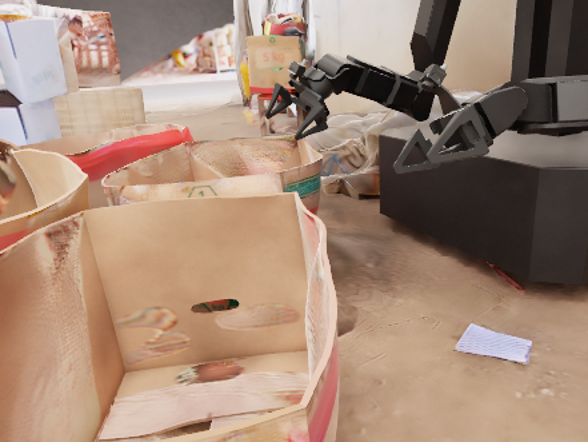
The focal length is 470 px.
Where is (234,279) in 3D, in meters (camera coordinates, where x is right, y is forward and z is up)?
(-0.088, 0.706, -0.087)

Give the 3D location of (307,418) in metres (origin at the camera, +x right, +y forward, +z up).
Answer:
(0.007, 0.247, -0.103)

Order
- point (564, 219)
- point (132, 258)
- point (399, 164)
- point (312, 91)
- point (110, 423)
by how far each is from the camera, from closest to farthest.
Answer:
point (110, 423)
point (132, 258)
point (399, 164)
point (564, 219)
point (312, 91)

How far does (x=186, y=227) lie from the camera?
664 mm

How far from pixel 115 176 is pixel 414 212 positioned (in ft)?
2.133

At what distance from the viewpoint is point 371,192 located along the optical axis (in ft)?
4.812

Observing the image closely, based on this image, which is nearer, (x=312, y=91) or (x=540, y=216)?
(x=540, y=216)

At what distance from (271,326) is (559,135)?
29.99 inches

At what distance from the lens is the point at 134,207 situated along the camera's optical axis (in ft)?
2.104

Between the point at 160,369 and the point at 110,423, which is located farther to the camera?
the point at 160,369

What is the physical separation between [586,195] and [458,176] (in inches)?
9.84

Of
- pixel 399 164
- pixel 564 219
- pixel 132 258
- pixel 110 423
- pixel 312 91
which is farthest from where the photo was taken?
pixel 312 91

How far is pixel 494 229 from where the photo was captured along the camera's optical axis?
2.875 feet

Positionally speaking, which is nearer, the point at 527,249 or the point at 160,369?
the point at 160,369

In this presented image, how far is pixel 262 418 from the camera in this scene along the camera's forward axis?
24.1cm

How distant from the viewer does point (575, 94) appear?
674 mm

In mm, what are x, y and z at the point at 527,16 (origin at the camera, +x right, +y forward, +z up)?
(518, 1015, 453)

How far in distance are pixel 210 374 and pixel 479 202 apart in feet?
1.924

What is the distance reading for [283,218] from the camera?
65.7 cm

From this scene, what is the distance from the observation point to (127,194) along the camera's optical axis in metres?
0.775

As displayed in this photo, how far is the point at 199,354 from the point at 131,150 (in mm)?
539

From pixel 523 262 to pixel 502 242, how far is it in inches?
2.22

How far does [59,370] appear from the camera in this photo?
0.554 metres
